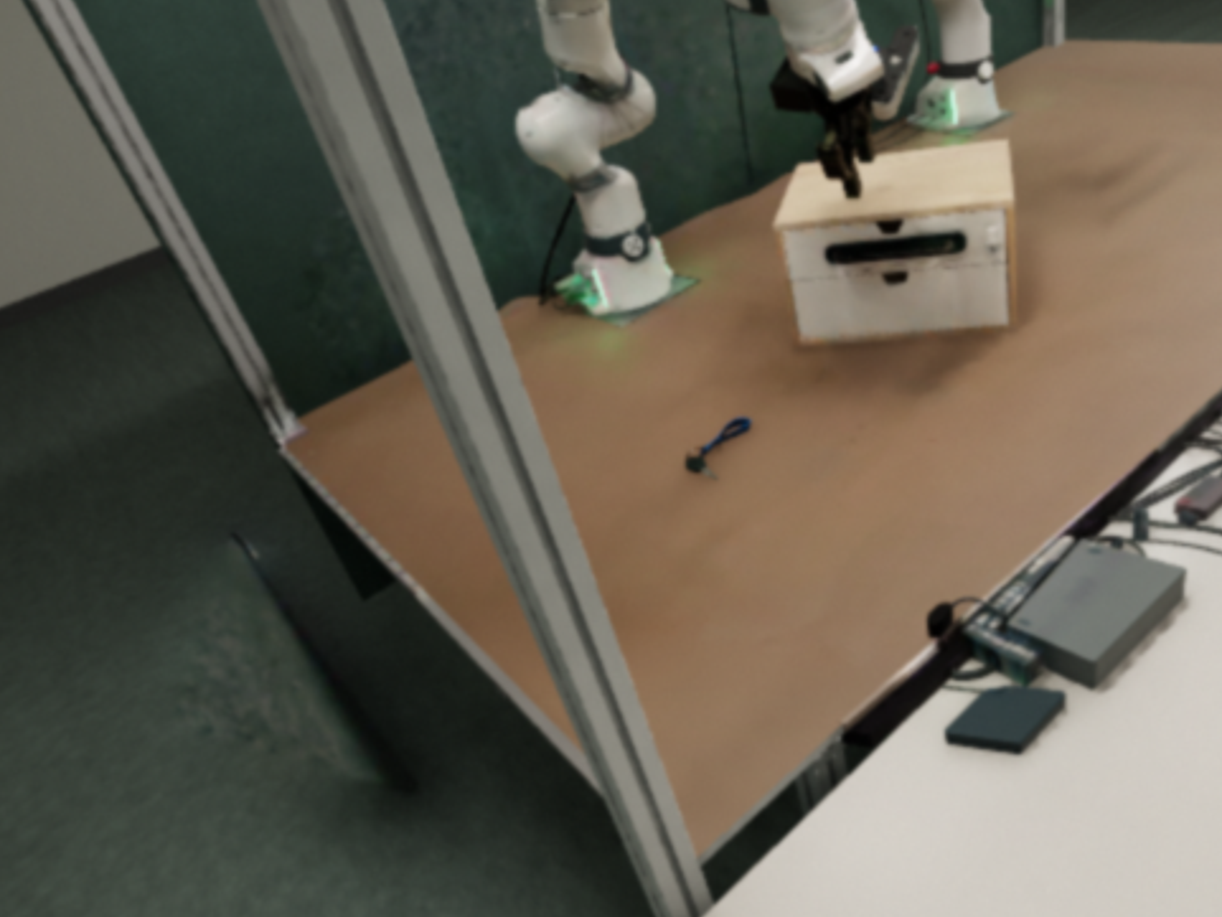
Would you mind estimating how wide the dock at 1101,593 is? I need it in centimeters.
=> Measured across, the dock at 1101,593 comes to 11.0 cm.
